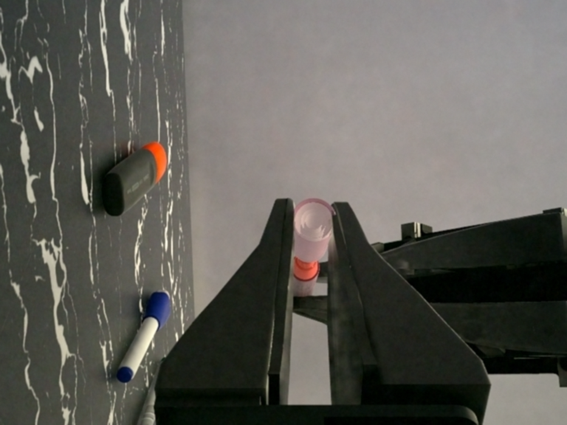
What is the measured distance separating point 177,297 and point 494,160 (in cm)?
35.6

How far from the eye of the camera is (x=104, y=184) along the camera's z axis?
0.36 m

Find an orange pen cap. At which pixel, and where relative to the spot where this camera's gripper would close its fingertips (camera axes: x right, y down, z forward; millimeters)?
(160,167), offset (-89, -40, 238)

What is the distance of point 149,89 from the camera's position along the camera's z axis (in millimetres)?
489

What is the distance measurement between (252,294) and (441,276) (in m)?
0.19

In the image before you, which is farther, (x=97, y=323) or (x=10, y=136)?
(x=97, y=323)

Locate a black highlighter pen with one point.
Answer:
(140, 167)

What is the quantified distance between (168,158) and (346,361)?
1.422 feet

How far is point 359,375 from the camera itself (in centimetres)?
14.0

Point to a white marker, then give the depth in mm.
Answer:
[125, 366], 394 mm

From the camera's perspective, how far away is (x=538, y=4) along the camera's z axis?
66.0cm

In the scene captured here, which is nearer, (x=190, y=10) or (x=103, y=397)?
(x=103, y=397)

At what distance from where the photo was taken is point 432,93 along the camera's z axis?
68.8 cm

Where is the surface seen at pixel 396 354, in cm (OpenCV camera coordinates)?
(2.3, 2.9, 13.7)

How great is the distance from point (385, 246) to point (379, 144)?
1.196 feet

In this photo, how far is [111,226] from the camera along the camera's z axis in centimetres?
38.2

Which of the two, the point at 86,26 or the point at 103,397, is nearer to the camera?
the point at 86,26

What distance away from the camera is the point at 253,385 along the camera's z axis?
12.7 centimetres

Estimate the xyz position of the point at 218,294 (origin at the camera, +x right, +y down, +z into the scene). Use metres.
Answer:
(-0.015, 0.019, 0.153)

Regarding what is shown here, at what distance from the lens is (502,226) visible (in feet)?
0.98
